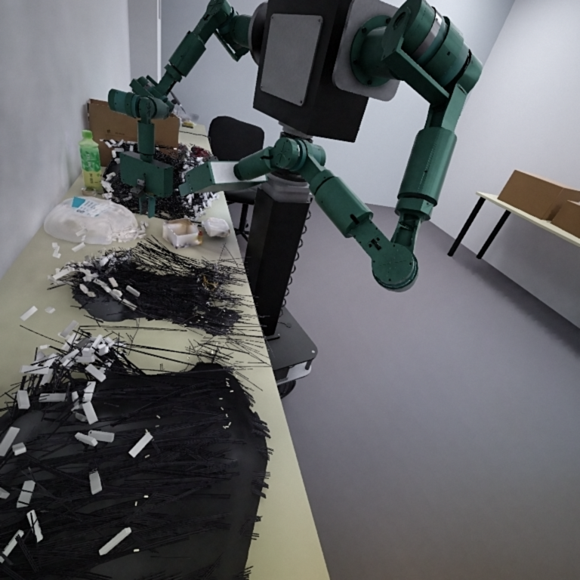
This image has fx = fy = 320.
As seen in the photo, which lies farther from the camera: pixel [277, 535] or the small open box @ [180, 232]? It's the small open box @ [180, 232].
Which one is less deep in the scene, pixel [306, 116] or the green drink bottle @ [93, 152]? Looks like pixel [306, 116].
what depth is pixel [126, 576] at The camera is 35.1 centimetres from pixel [126, 576].
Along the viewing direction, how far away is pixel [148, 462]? Estimated at 43.6 centimetres.
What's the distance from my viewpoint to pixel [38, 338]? Roughly 64.5 centimetres from the viewpoint.
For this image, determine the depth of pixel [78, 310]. About 73.0 centimetres from the camera.
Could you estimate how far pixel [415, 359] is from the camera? I'd say 204.8 centimetres.
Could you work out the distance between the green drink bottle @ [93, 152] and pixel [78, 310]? About 74.8 centimetres.
